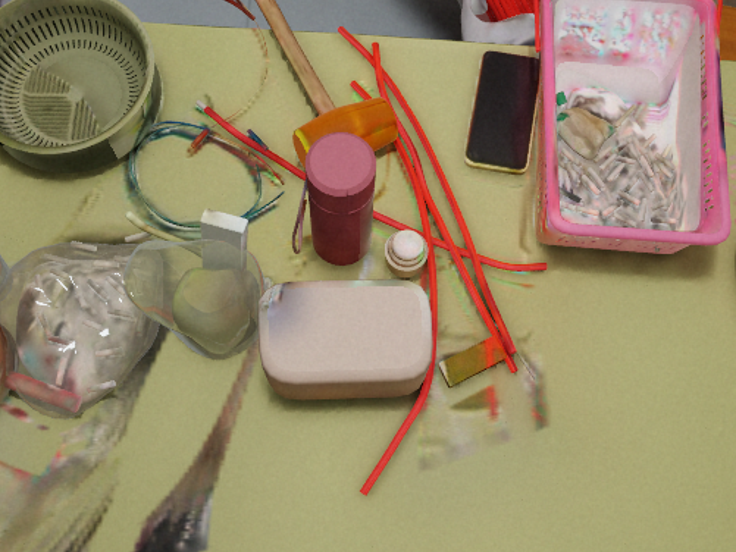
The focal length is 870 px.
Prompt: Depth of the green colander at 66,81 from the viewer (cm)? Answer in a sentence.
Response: Looking through the camera, the green colander at 66,81 is about 111.5 cm away.

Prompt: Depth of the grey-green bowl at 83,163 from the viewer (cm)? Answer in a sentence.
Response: Looking through the camera, the grey-green bowl at 83,163 is about 105.9 cm away.

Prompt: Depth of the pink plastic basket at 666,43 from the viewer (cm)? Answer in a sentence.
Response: Looking through the camera, the pink plastic basket at 666,43 is about 111.2 cm away.

